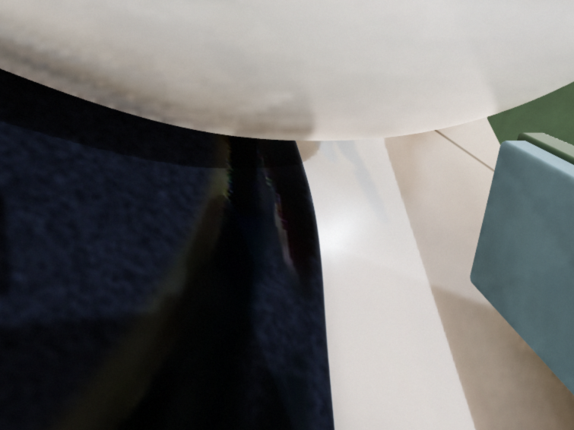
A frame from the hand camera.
end effector centering move for the spot at (96, 367) ... left 2cm and down 5cm
gripper lateral delta to the spot at (17, 71) ... left 3cm
distance camera to the spot at (96, 367) ... 13cm
remaining stroke from the gripper tips to the spot at (17, 71) ... 4cm
